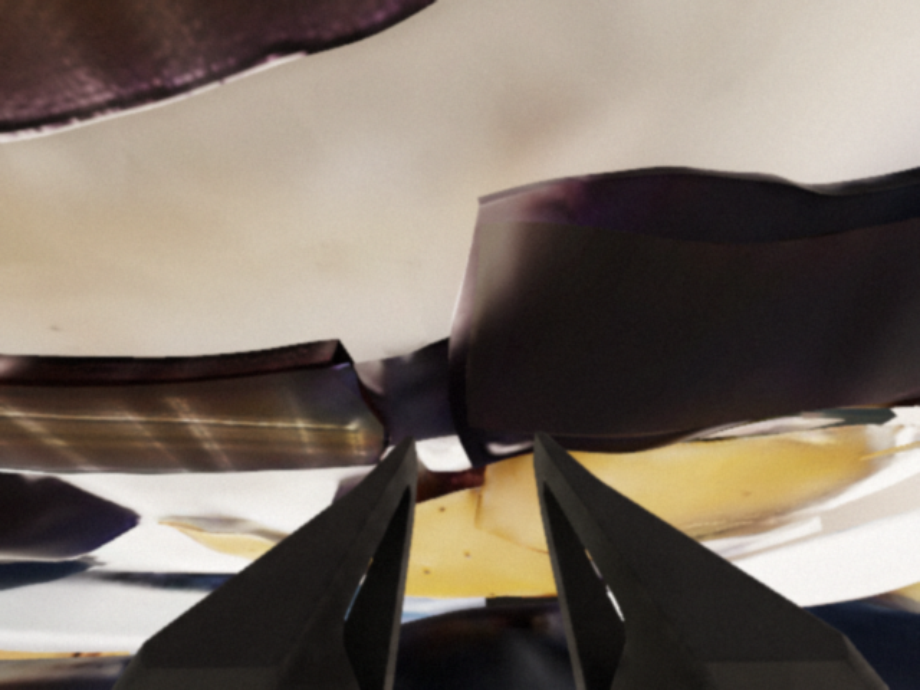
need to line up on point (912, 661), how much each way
Right: 271 mm; down: 185 mm.

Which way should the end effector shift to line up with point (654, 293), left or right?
Right.

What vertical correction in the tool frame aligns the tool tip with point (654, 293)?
Up: 34 mm.

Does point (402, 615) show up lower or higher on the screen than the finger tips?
Lower.

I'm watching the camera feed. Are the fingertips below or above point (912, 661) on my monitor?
Above.

